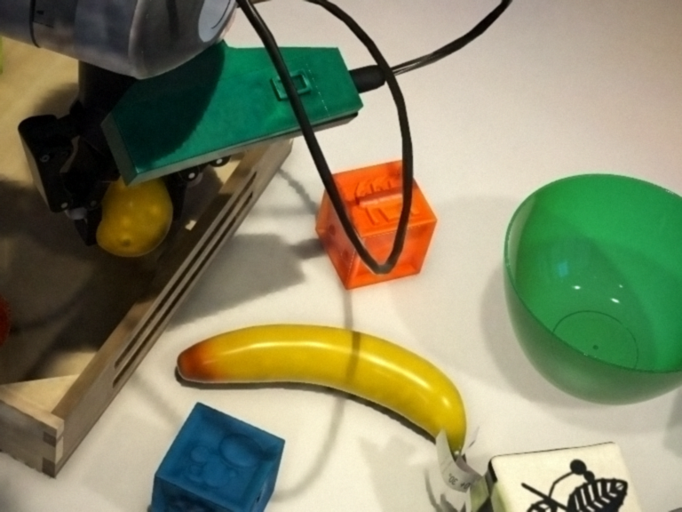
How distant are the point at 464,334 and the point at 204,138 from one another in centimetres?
28.0

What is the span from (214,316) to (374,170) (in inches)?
5.43

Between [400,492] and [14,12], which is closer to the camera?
[14,12]

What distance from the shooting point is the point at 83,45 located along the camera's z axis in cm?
69.4

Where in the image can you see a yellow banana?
[246,349]

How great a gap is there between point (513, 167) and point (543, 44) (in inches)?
5.27

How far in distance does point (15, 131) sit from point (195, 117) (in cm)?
28.8

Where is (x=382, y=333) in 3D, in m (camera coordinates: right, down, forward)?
(0.026, 0.049, 0.998)

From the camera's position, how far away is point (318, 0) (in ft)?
2.919

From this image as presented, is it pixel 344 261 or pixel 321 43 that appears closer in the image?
pixel 344 261

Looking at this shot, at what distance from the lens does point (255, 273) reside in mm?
1012

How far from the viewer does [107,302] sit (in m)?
0.973

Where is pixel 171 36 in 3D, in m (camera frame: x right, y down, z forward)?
(-0.073, -0.095, 0.691)

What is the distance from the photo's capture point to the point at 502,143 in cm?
112.1

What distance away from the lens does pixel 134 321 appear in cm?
90.8

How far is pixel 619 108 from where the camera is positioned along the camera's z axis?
3.819 ft

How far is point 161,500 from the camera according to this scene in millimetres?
866

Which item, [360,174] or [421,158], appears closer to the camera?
[360,174]
